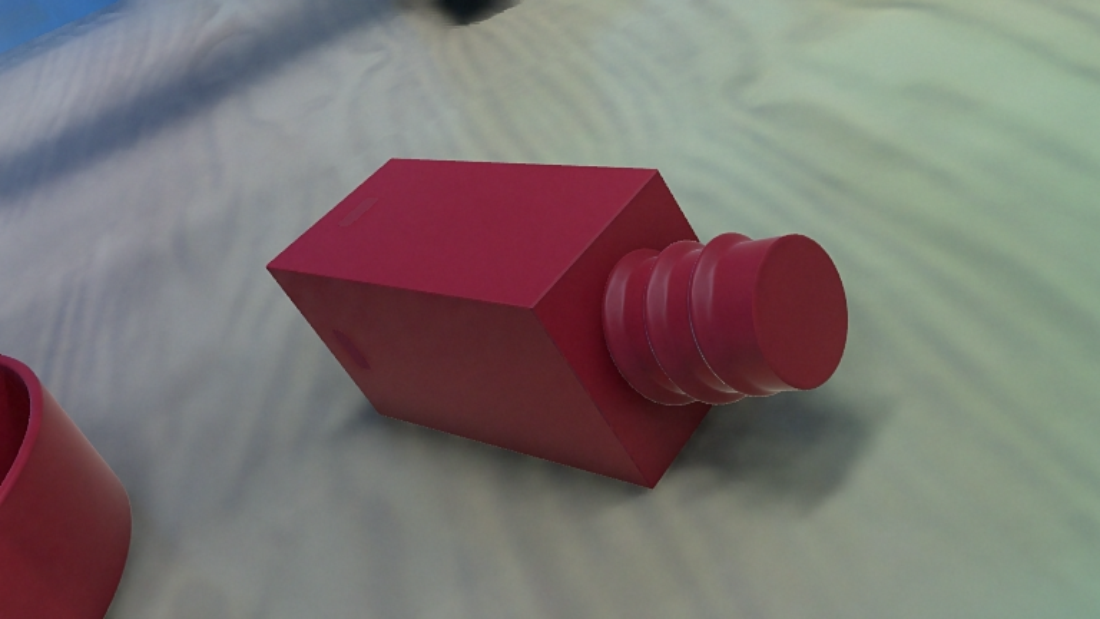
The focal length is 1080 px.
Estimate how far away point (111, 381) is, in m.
0.250
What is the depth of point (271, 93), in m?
0.382
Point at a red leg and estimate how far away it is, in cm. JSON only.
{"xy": [586, 351], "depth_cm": 15.5}
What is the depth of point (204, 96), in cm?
40.8
